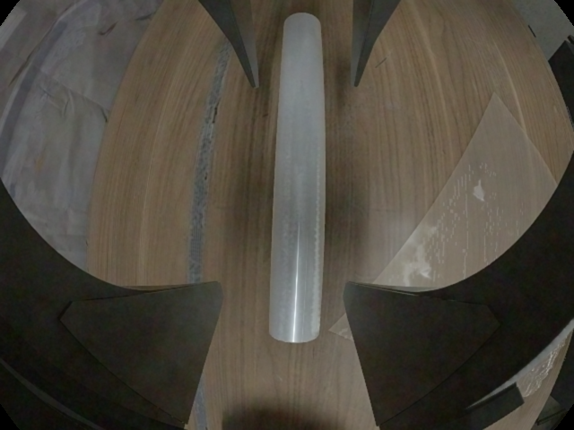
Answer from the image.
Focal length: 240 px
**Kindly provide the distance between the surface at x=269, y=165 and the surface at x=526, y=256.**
21.5 cm.

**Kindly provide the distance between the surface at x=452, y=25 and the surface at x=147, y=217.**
46.4 cm.

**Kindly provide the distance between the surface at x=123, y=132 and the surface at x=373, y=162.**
36.7 cm.

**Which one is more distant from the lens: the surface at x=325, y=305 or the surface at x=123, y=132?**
The surface at x=123, y=132.

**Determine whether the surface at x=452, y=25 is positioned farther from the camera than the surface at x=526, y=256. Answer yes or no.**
Yes.

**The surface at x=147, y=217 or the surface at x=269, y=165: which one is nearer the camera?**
The surface at x=269, y=165.

